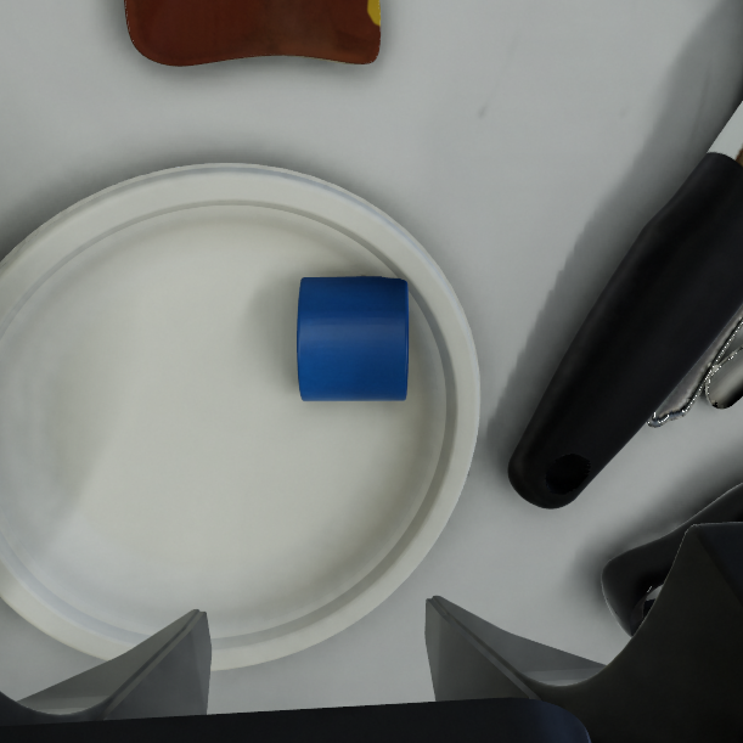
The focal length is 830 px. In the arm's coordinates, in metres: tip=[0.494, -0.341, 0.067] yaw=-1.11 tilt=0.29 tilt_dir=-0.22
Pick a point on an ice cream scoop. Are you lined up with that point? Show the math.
Ice cream scoop: pixel (699, 240)
Where the gripper would land: (253, 416)
Gap right in the picture ≈ 0.126 m
Gap up in the picture ≈ 0.046 m
Picture right, in the arm's axes = (cos(yaw), sin(yaw)) = (cos(-1.11), sin(-1.11)) = (0.445, -0.896)
Picture up, in the arm's axes = (-sin(yaw), cos(yaw)) = (0.896, 0.445)
Move = gap right × picture right + gap up × picture up = 0.126 × (0.445, -0.896) + 0.046 × (0.896, 0.445) = (0.097, -0.092) m
Goal = tip + move = (0.494, -0.341) + (0.097, -0.092) = (0.591, -0.433) m
Length of the move = √(0.097² + (-0.092)²) = 0.134 m
Lined up (within 0.02 m)? 0.134 ≥ 0.02, so no
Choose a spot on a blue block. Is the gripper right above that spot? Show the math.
Blue block: pixel (353, 321)
Where the gripper would land: (253, 416)
Gap right in the picture ≈ 0.026 m
Gap up in the picture ≈ 0.033 m
Picture right, in the arm's axes = (cos(yaw), sin(yaw)) = (cos(-1.11), sin(-1.11)) = (0.445, -0.896)
Picture up, in the arm's axes = (-sin(yaw), cos(yaw)) = (0.896, 0.445)
Move = gap right × picture right + gap up × picture up = 0.026 × (0.445, -0.896) + 0.033 × (0.896, 0.445) = (0.041, -0.009) m
Goal = tip + move = (0.494, -0.341) + (0.041, -0.009) = (0.535, -0.350) m
Length of the move = √(0.041² + (-0.009)²) = 0.042 m
Lined up (within 0.02 m)? 0.042 ≥ 0.02, so no
